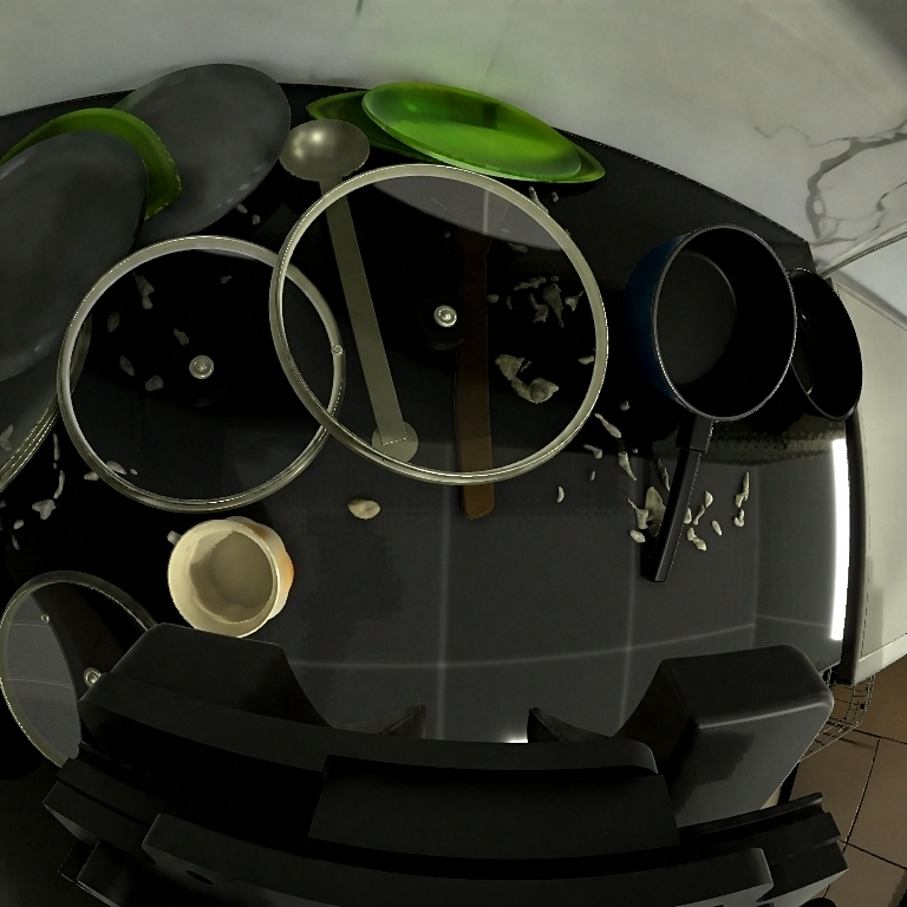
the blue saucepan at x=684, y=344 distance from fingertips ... 0.345m
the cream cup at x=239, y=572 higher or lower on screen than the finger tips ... higher
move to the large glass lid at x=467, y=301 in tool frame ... left 0.017m / up 0.125m / forward 0.223m
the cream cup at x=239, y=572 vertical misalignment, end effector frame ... down 0.031m
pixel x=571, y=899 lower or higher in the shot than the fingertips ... lower
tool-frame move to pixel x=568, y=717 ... right 0.070m / down 0.164m / forward 0.132m
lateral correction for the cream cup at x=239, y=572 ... left
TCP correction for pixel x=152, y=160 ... left 0.251m / up 0.255m
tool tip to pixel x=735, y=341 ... 0.389m
